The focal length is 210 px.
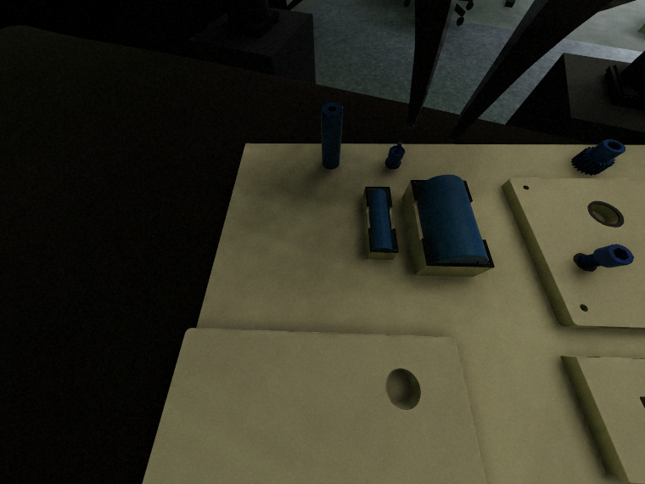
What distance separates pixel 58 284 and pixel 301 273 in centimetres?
18.0

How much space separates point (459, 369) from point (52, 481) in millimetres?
218

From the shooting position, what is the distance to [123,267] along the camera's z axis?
15.8cm

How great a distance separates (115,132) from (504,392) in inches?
15.51

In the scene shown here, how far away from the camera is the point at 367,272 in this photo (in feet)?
0.478

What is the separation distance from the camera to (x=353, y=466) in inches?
3.68

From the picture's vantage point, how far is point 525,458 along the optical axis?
10.4 cm

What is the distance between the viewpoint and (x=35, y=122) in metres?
0.235

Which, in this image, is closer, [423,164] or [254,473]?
[254,473]

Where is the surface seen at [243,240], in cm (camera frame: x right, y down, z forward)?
(-5.9, -0.1, 15.8)

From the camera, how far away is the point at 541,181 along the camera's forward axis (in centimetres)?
16.6

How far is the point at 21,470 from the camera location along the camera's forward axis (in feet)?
0.360

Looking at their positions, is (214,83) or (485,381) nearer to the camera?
(485,381)

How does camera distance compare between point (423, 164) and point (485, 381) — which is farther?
point (423, 164)

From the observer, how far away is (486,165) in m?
0.186

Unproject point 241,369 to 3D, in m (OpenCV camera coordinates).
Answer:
(-0.043, 0.067, 0.110)

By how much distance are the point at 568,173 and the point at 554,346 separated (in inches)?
5.93
